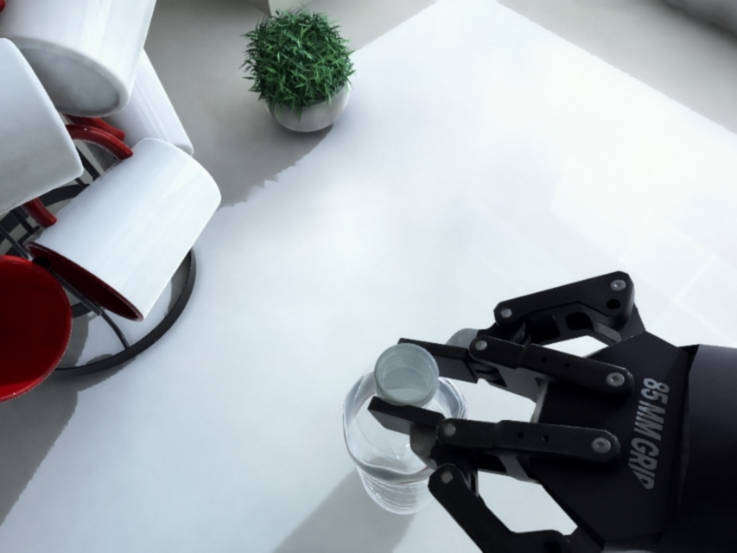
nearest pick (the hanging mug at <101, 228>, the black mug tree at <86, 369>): the hanging mug
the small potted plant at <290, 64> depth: 541 mm
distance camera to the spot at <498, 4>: 756 mm
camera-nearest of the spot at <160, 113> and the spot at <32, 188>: the spot at <32, 188>
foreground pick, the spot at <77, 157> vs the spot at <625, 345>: the spot at <625, 345>
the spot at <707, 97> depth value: 632 mm
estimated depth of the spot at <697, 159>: 577 mm
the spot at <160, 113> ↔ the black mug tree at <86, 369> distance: 226 mm
